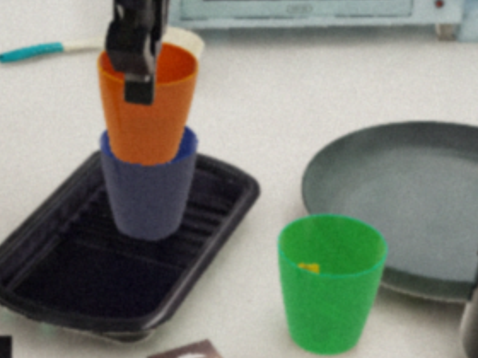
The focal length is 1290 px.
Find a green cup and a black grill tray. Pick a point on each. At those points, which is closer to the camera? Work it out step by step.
Green cup: at (316, 304), depth ≈ 89.0 cm
Black grill tray: at (127, 285), depth ≈ 98.0 cm
Compare the depths: 89.0 < 98.0
Answer: green cup
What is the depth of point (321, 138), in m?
1.21
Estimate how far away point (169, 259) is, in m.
1.01
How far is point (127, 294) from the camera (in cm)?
97.0
